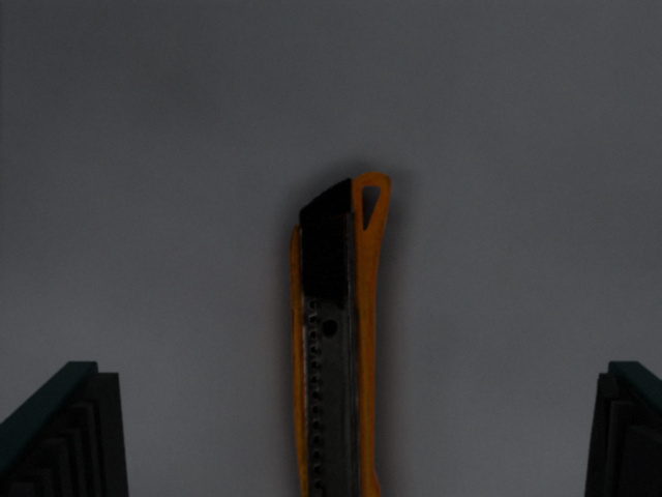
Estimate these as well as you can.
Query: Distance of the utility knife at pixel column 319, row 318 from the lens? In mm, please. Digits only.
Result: 228
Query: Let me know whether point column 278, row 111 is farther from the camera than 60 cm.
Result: no
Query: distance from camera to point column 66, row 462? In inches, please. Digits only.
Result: 2.8
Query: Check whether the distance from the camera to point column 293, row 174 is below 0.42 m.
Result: yes
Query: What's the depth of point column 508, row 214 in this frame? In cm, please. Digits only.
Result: 23.4
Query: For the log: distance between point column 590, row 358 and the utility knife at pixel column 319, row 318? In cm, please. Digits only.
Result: 10.0
